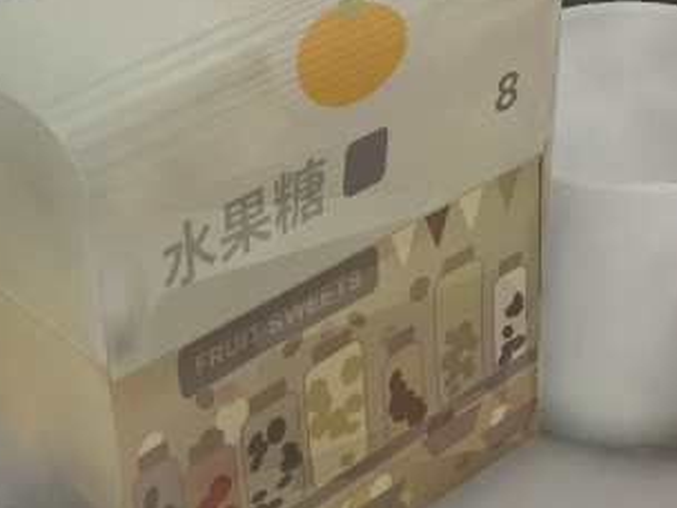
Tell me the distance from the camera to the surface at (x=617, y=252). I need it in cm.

45.4

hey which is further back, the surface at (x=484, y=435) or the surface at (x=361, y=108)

surface at (x=484, y=435)

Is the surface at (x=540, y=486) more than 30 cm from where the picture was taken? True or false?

True.

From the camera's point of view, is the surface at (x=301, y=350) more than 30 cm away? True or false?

True.

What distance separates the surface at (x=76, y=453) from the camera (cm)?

41.7

